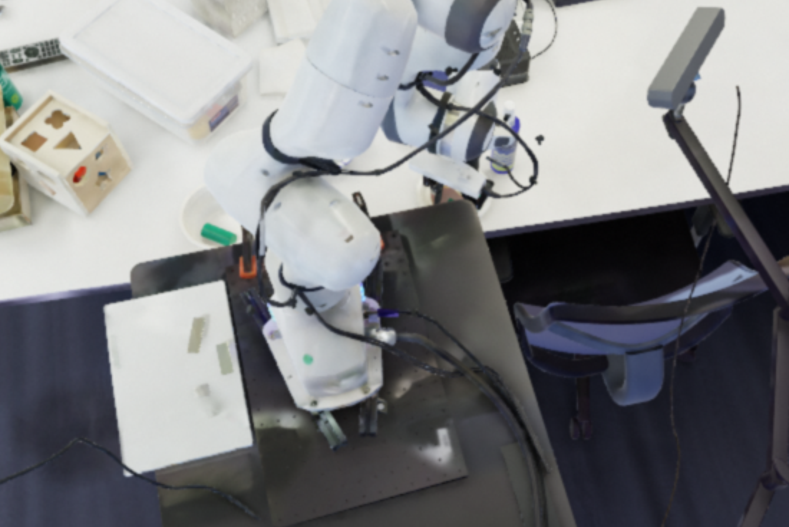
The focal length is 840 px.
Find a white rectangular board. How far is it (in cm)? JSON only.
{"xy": [159, 397], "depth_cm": 131.7}
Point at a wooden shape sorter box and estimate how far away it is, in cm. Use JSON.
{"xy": [49, 121], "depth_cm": 158.4}
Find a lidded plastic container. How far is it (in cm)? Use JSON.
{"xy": [149, 46], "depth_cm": 164.0}
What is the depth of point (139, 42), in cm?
164.2
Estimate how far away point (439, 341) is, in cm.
140.3
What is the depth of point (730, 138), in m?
1.79
